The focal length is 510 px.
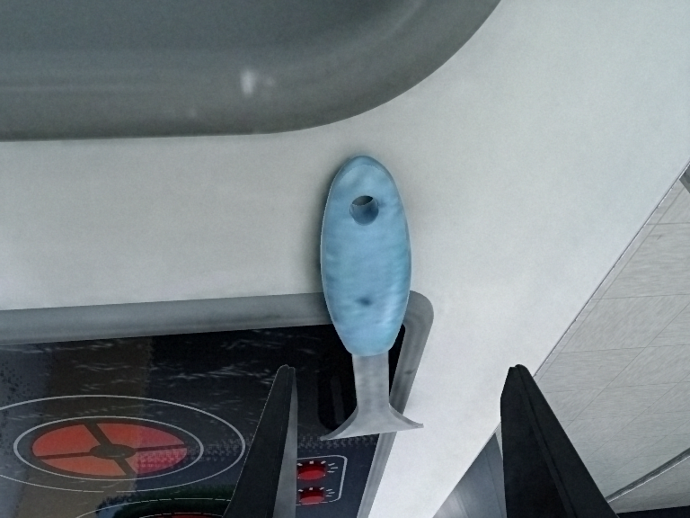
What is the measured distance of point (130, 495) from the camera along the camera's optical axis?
219 mm

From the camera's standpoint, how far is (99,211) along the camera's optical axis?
99mm

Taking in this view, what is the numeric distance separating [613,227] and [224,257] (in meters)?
0.090

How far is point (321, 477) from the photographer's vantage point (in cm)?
22.7

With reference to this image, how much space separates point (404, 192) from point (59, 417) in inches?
5.05

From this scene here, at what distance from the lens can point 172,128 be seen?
3.17 inches

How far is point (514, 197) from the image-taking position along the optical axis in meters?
0.108

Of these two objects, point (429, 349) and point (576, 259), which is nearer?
point (576, 259)

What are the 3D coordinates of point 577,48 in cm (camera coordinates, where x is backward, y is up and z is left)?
(-8.3, 3.4, -3.8)

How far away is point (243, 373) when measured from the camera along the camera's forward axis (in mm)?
146

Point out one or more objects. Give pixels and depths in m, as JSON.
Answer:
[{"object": "spatula", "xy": [366, 275], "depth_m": 0.105}]

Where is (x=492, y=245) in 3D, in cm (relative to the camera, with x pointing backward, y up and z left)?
(-12.0, 0.3, -3.5)

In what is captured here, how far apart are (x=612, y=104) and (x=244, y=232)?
7.5cm

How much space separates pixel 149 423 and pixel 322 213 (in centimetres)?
10.4

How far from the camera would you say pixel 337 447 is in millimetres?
200

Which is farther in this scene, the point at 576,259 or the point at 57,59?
the point at 576,259

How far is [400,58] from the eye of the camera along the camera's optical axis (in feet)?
0.247

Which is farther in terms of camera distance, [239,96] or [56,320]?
[56,320]
